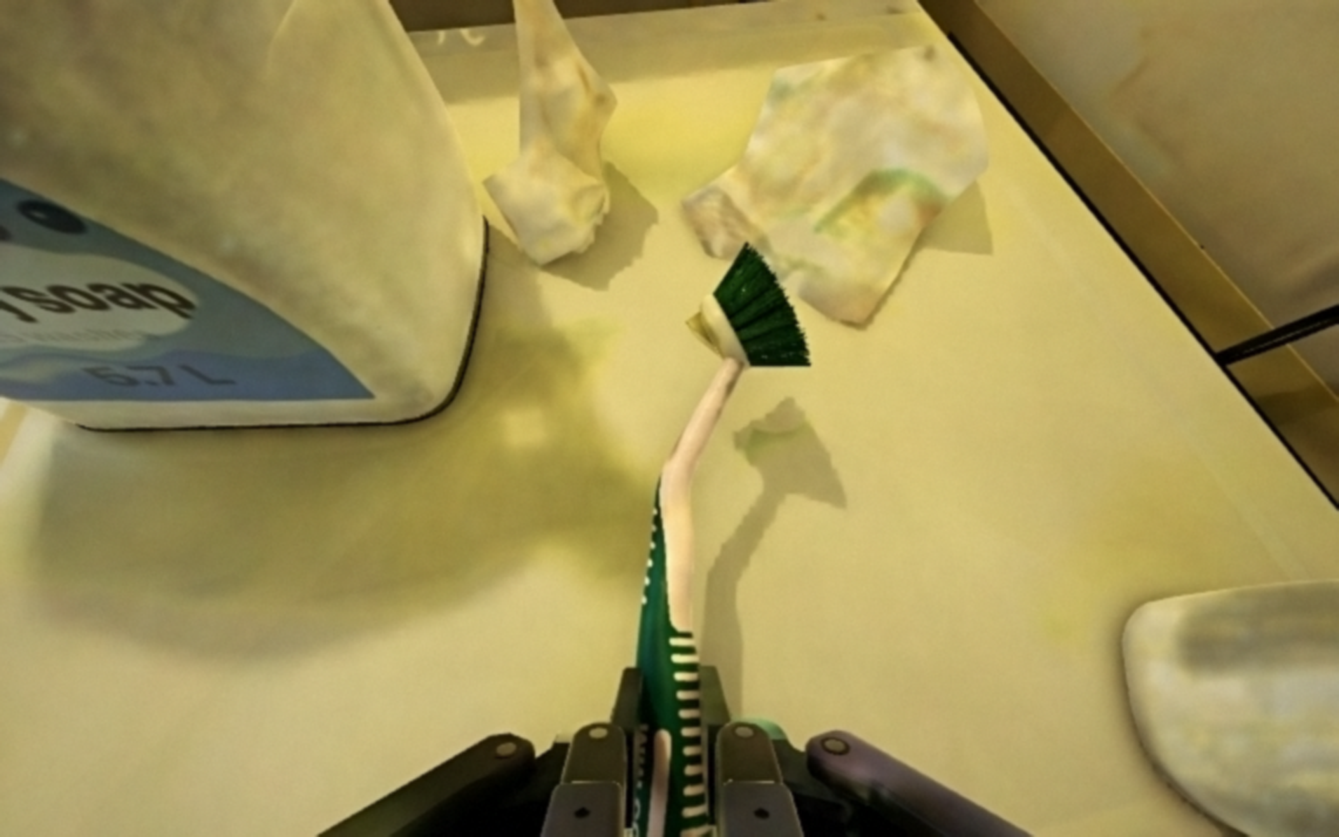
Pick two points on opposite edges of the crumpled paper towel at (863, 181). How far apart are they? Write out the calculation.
True size ≈ 14.0 cm
Endpoints: (764, 101), (922, 228)
Size in pixels = √((922 - 764)² + (228 - 101)²) = 203 px
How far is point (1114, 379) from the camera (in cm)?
25.8
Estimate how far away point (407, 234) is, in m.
0.19
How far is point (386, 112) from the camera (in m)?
0.19
